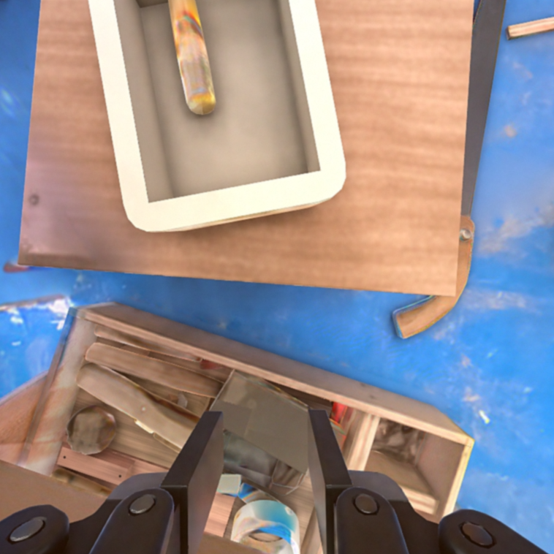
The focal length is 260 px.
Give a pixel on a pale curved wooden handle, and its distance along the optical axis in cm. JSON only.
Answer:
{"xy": [104, 385], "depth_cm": 29.4}

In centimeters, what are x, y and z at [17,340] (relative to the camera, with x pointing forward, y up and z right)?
(37.9, -9.2, -37.7)

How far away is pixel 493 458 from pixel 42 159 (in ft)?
1.962

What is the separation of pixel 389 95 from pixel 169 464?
455 millimetres

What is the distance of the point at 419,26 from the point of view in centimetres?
17.0

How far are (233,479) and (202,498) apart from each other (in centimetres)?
32.0

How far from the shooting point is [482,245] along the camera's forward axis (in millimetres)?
367

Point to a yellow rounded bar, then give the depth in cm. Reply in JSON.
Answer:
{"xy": [197, 63], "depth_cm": 14.9}

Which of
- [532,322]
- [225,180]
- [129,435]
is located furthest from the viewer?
[532,322]

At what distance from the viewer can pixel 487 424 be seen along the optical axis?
14.27 inches

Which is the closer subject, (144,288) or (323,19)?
(323,19)

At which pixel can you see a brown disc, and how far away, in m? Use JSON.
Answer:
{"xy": [89, 427], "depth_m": 0.314}

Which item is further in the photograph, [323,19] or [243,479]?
[243,479]

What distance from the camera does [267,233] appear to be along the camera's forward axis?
17.0cm

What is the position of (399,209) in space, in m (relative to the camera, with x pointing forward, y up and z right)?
(0.169, 0.044, 0.080)

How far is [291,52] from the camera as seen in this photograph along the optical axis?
5.77 inches

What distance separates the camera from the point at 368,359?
14.47 inches

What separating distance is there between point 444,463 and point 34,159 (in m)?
0.484

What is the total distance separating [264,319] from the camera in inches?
14.64

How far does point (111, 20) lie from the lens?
13.2 centimetres
